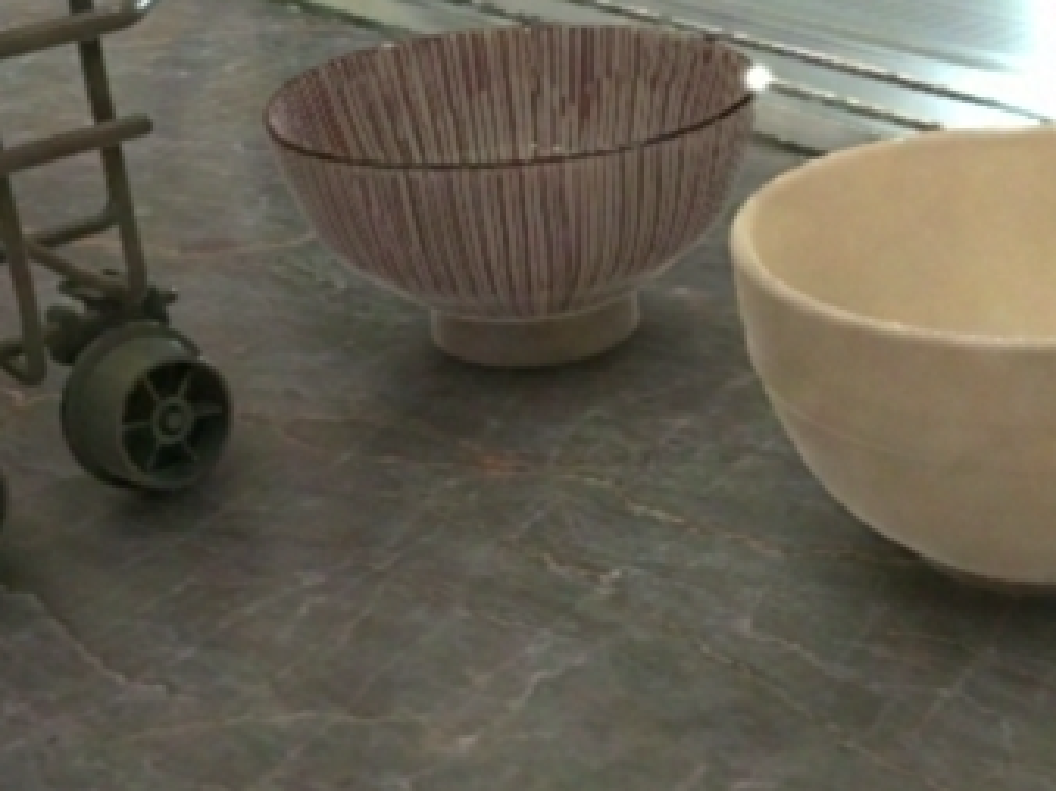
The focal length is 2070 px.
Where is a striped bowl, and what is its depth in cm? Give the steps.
Location: (570, 204)
Endpoints: (291, 195), (734, 195)
Size in the image = 734 - 291 = 443 px
Physical size ≈ 9.7 cm
Distance from the camera = focal length × physical size / size in the image = 2070 × 9.7 / 443 = 45.3 cm
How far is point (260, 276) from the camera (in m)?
0.54
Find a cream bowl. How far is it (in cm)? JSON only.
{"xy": [895, 329], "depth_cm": 32.5}
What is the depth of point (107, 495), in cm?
43.5
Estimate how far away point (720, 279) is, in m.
0.52
